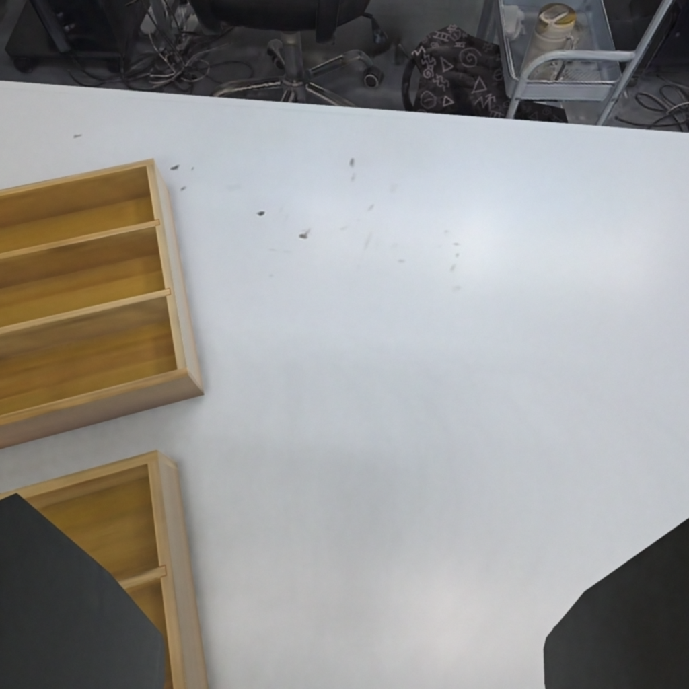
alignment move for the surface at (x=161, y=323), in cm?
Left by 14.8 centimetres and up by 7.3 centimetres.
How should I move — left/right, up/down — so the gripper aims at the surface at (x=48, y=384), in cm?
Left by 22.5 centimetres and up by 2.5 centimetres.
need to line up on the surface at (x=92, y=200), how much each way
I need it in cm.
Left by 22.6 centimetres and up by 18.6 centimetres.
What's the along-axis gap between the gripper tips and the surface at (x=92, y=200), in cm?
Roughly 33.6 centimetres.
How far does the hand have to reach forward to get level with the surface at (x=161, y=323), in cm?
Roughly 29.6 centimetres.
